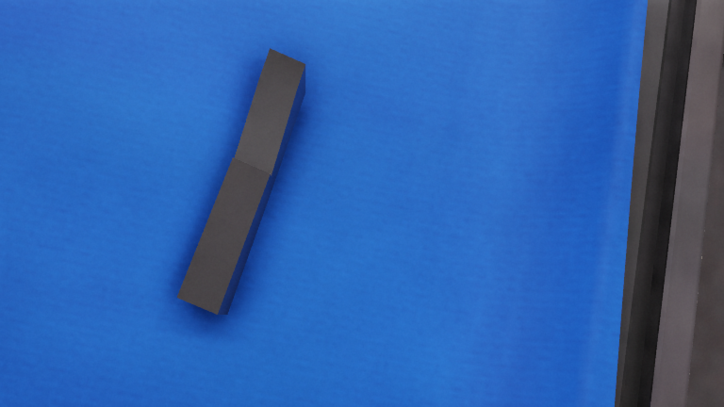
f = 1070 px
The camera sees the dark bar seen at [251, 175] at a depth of 0.220 m.
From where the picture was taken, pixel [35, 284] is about 0.214 m away.
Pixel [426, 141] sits 0.232 m from the camera.
